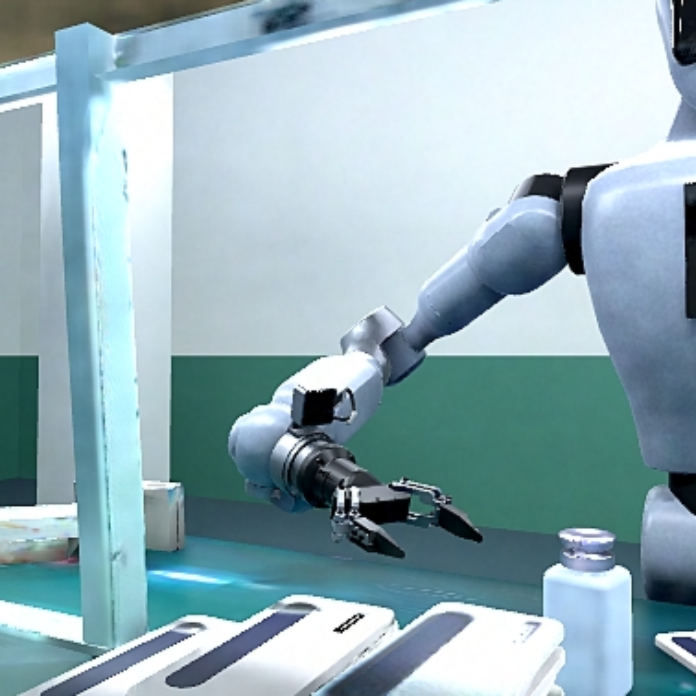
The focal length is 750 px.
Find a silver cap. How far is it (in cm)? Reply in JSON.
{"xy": [595, 549], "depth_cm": 55.0}
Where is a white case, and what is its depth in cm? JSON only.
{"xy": [440, 663], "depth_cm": 37.8}
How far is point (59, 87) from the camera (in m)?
0.623
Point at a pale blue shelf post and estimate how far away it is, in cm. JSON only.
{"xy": [102, 225], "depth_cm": 62.0}
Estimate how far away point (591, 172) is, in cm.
87.6
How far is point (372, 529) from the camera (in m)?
0.640
